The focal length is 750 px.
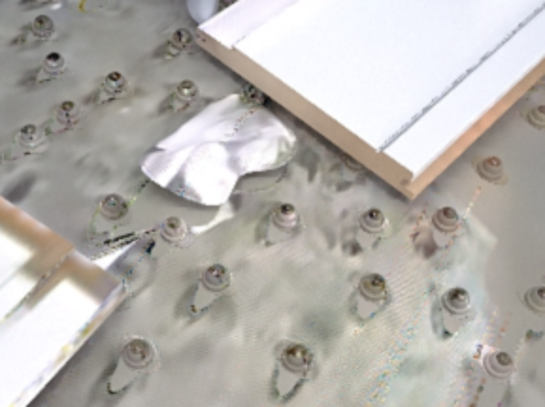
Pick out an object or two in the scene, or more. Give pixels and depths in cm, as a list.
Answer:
- crumpled white cloth (208, 157): 75.3 cm
- long white board (368, 14): 84.2 cm

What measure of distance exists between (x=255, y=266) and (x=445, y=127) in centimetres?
23.6

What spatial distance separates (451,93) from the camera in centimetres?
77.8

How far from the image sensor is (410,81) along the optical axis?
31.02 inches

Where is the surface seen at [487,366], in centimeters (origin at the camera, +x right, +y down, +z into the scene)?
(19.2, 14.6, 66.6)

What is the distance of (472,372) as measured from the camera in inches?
26.31

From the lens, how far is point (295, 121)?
0.82 meters

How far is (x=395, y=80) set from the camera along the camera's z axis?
0.79 m

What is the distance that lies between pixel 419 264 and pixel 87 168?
345 mm

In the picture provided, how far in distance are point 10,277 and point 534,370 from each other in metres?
0.47

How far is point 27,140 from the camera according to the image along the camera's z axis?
29.94 inches

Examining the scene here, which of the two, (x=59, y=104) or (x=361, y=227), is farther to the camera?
(x=59, y=104)

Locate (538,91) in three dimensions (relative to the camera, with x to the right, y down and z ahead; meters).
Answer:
(0.308, -0.130, 0.874)

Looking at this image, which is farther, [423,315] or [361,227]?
[361,227]

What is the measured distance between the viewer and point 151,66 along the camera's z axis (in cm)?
84.6

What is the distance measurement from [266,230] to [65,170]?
213 mm

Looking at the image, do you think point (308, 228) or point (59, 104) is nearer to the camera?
point (308, 228)

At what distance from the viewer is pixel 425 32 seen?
83.2 cm
